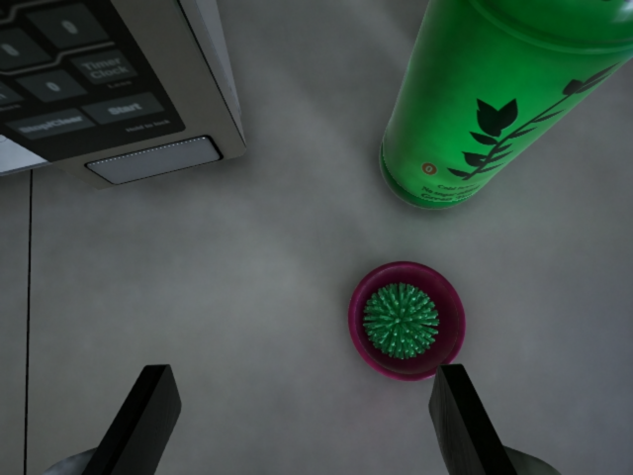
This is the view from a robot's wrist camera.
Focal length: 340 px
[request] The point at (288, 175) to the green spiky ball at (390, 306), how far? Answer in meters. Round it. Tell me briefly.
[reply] My estimate is 0.11 m.
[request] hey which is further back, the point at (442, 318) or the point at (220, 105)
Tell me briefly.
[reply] That would be the point at (442, 318).
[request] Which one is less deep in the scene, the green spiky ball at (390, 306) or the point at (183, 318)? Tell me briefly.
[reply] The green spiky ball at (390, 306) sits closer.
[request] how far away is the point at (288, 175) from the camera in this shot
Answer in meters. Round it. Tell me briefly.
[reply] I'd estimate 0.23 m.
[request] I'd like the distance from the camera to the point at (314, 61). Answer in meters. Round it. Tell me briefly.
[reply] It's about 0.25 m away.
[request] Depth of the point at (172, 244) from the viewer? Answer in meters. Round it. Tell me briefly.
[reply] Approximately 0.22 m.
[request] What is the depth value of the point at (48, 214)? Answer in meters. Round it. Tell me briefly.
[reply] Around 0.23 m.
